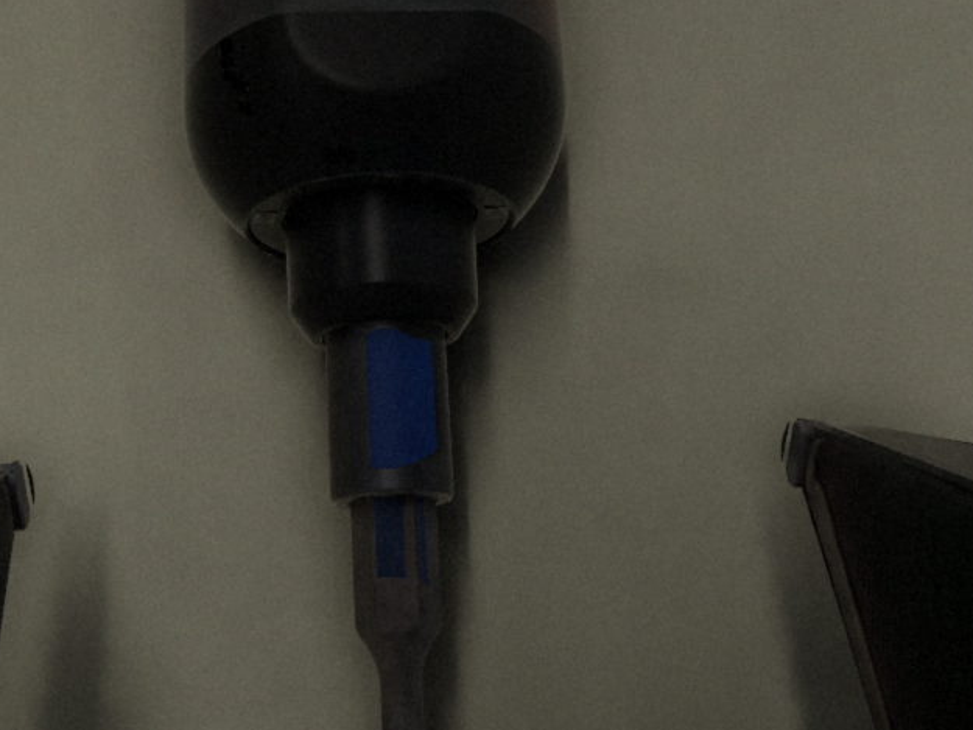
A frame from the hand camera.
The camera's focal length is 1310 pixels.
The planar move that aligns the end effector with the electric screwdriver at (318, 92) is 1 cm to the left and 3 cm up.
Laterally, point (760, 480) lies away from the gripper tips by 4 cm to the right.
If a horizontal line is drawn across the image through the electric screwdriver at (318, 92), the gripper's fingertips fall below it.
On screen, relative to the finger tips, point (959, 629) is lower.
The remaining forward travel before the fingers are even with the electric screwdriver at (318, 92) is 1 cm.
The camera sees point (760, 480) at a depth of 13 cm.
